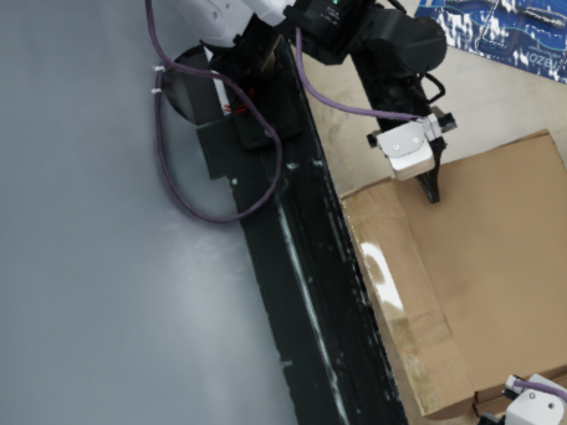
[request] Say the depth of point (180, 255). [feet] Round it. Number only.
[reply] 9
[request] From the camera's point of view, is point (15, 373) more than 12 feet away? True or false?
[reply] false
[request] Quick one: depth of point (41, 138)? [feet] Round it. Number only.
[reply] 9
